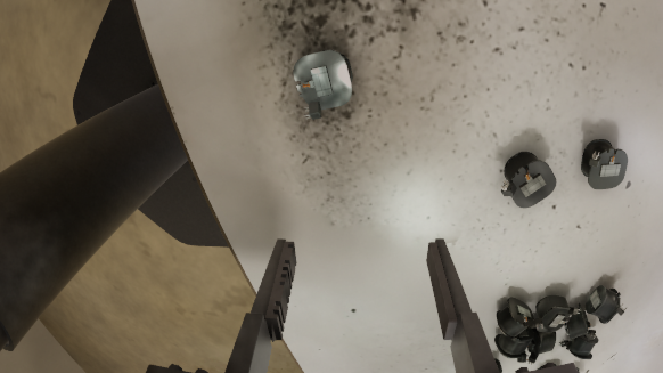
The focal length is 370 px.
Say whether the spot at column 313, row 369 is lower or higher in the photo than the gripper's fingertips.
lower
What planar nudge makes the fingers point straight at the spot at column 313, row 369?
5.1 centimetres left; 27.1 centimetres down
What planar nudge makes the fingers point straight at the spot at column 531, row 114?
11.8 centimetres right; 2.8 centimetres up
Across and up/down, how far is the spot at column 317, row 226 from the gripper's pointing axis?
3.3 centimetres left; 6.8 centimetres down
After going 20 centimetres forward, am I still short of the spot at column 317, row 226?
no
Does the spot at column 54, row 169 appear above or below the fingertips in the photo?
above
